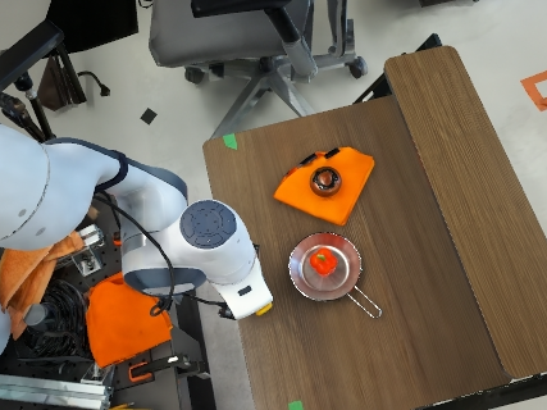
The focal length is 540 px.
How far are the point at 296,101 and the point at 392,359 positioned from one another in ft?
3.74

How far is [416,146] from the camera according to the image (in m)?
0.97

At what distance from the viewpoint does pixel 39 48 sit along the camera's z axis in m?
0.93

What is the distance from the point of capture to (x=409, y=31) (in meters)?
2.13

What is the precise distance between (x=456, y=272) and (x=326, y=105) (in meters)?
1.15

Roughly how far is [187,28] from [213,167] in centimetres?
69.8

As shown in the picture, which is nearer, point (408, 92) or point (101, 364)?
point (101, 364)

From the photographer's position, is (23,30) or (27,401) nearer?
(27,401)

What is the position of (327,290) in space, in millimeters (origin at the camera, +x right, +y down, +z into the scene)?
(102, 161, 1013)

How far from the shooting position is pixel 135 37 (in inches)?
88.60

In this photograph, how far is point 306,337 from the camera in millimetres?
982

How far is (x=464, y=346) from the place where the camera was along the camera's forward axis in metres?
0.95

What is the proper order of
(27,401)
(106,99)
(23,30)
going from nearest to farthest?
(27,401), (106,99), (23,30)

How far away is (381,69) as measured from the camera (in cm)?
206.5

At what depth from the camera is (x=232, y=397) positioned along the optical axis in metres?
1.63

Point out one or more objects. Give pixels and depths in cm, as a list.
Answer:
- orange folded cloth (346,163): 110.2 cm
- clamp (197,367): 102.4 cm
- grey cylinder (45,322): 96.7 cm
- grey office chair (267,35): 162.2 cm
- silver pan (343,255): 103.7 cm
- black cable coil (77,332): 100.4 cm

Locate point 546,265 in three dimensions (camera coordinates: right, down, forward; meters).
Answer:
(0.446, 0.099, 0.864)

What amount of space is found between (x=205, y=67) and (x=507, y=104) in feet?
3.70
